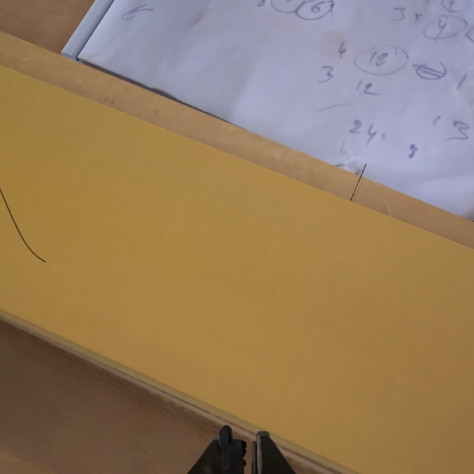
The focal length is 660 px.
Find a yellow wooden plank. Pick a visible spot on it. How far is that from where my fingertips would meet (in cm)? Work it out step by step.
Where the fingertips would meet: at (243, 442), depth ~ 11.1 cm
Yellow wooden plank: at (24, 232), depth ~ 18.9 cm
Forward = object depth - fingertip depth = 18.9 - 11.1 = 7.8 cm
Right of the fingertips ~ -6.2 cm
Down from the fingertips ~ -3.4 cm
Distance = sqrt(forward**2 + right**2 + down**2) = sqrt(7.8**2 + (-6.2)**2 + (-3.4)**2) = 10.5 cm
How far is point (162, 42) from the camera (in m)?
0.267
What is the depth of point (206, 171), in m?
0.194
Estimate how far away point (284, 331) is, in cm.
17.7
